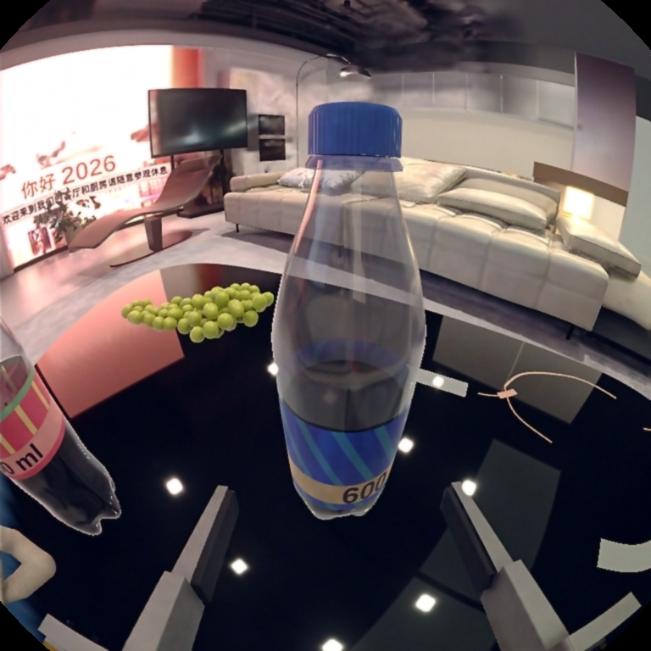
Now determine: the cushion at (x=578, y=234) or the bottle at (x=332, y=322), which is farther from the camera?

The cushion.

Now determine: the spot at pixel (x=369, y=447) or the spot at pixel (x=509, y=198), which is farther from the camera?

The spot at pixel (x=509, y=198).

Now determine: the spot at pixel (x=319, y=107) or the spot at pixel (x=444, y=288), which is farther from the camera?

The spot at pixel (x=444, y=288).

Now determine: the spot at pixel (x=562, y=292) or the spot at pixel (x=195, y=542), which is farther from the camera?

The spot at pixel (x=562, y=292).

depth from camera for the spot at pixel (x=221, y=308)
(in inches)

15.4 in.

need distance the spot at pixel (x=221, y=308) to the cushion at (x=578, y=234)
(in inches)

57.3 in.

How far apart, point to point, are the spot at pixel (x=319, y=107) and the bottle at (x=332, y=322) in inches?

2.6 in.

